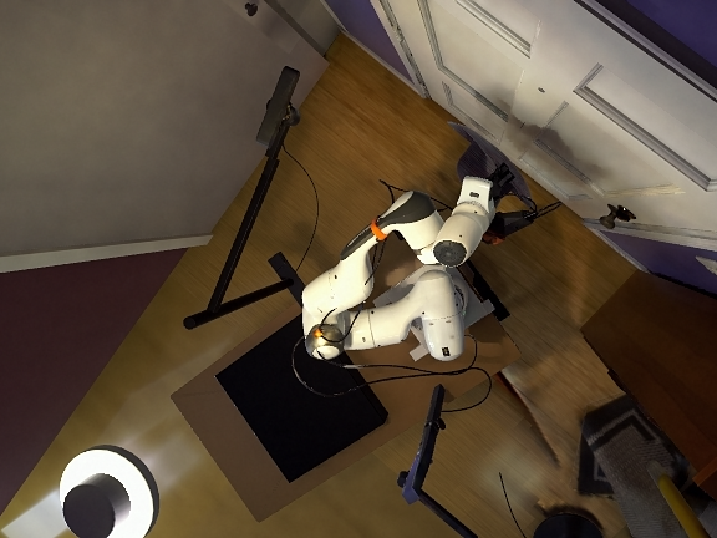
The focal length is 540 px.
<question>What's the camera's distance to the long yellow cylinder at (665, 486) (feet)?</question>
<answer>7.6 ft</answer>
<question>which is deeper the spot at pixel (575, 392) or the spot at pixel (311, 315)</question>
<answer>the spot at pixel (575, 392)</answer>
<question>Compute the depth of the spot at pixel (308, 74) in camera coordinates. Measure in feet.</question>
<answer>8.5 ft</answer>
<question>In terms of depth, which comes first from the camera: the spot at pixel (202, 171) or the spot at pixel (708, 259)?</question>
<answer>the spot at pixel (708, 259)</answer>
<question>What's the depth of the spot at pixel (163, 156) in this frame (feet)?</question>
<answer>6.7 ft</answer>
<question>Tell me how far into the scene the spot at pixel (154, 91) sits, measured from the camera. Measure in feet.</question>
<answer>5.7 ft</answer>
